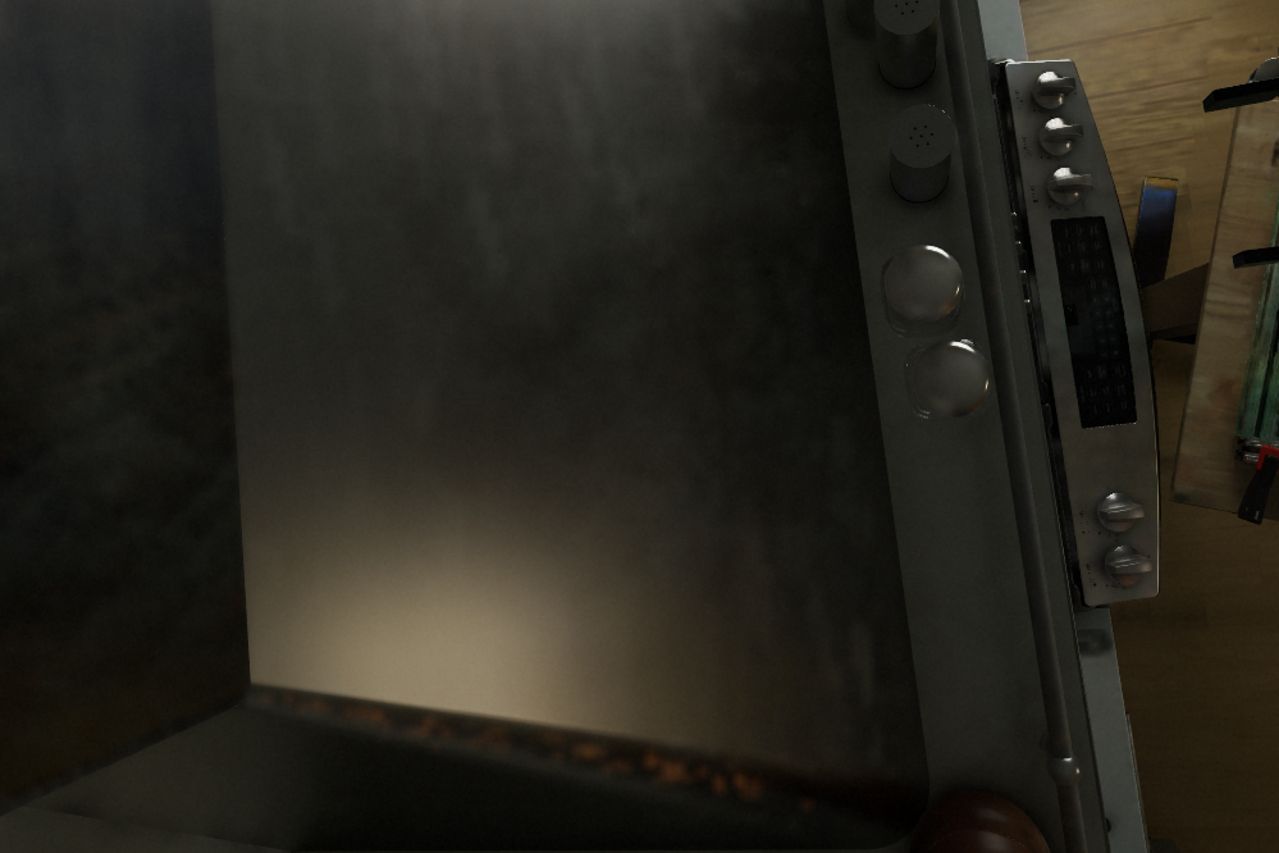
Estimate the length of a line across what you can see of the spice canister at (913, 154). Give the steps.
Real size ≈ 2.9 cm
Endpoints: (890, 154), (952, 154)
Size in the image = 952 − 890 = 62 px
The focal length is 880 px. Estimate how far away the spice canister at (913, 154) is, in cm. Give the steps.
Distance = focal length × real size / size in the image = 880 × 2.9 / 62 = 41.2 cm
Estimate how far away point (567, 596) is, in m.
0.313
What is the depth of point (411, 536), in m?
0.271
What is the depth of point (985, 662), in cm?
47.7
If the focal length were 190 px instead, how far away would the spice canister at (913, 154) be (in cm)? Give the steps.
Distance = focal length × real size / size in the image = 190 × 2.9 / 62 = 8.9 cm
